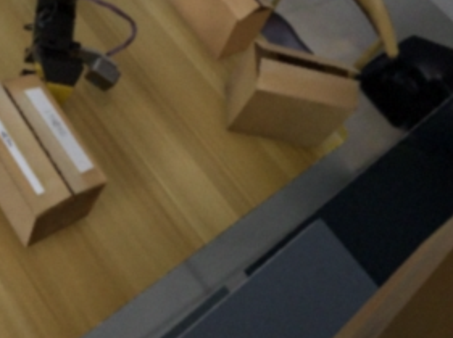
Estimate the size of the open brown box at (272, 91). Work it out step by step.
Real span: about 24.1 cm
Endpoints: (225, 82), (357, 108)
Span in pixels = sqrt((357 - 225)^2 + (108 - 82)^2) = 135 px
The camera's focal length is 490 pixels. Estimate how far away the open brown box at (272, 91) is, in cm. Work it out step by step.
Distance from the camera = focal length * real span / span in pixels = 490 * 24.1 / 135 = 87.5 cm
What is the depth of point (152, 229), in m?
0.739
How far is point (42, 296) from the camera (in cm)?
63.8
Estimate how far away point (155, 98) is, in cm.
87.2
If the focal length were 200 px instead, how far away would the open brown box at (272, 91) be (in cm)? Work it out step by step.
Distance from the camera = focal length * real span / span in pixels = 200 * 24.1 / 135 = 35.7 cm
